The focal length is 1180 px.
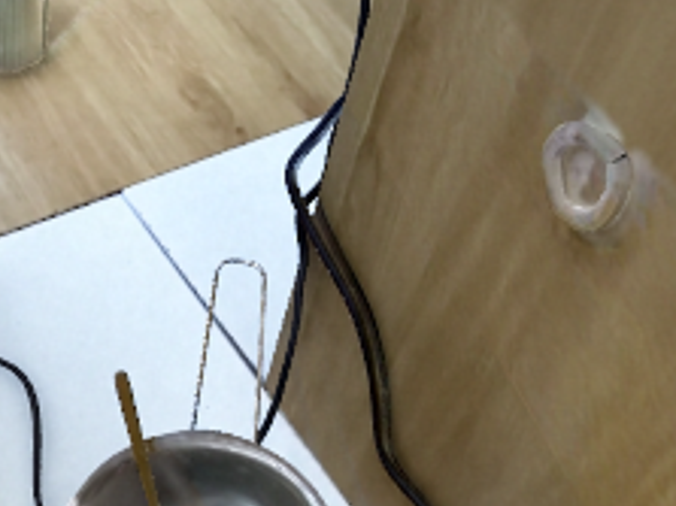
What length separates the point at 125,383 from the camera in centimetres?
53.4

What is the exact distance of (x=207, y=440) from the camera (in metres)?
0.552

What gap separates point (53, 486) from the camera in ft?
2.142

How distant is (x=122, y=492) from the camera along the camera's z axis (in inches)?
21.56

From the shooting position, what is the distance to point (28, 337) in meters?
0.714

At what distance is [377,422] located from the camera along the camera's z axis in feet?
2.003

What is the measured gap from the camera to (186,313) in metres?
0.751

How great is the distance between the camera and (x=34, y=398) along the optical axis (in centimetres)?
68.2

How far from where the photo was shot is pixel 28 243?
76.1 cm
